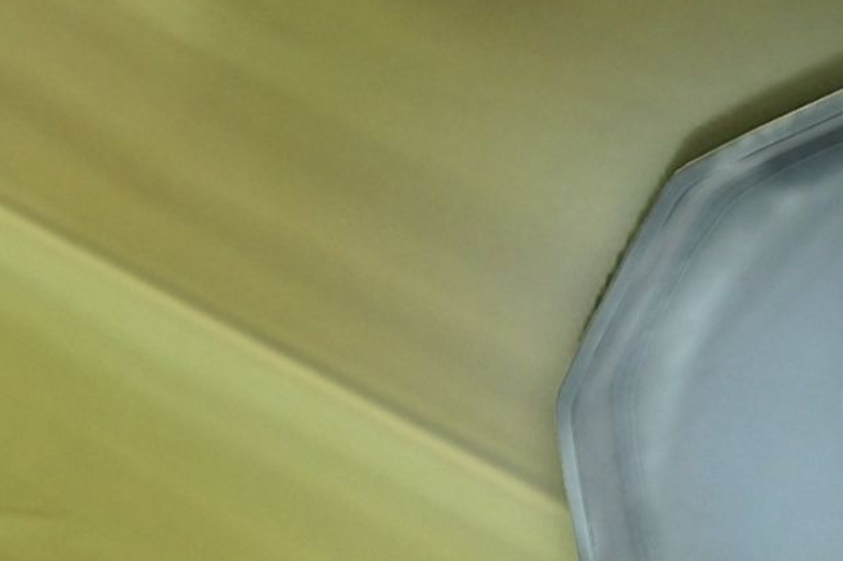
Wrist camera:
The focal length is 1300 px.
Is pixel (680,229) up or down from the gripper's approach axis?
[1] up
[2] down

2

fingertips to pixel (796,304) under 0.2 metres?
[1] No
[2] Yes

2

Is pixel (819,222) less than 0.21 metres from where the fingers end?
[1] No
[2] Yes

2

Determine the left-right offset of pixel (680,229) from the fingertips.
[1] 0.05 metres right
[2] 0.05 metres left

1

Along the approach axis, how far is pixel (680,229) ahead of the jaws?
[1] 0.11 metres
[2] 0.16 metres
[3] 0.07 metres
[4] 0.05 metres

3

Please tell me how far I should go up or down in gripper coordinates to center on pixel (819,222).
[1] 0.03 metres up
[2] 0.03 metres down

2

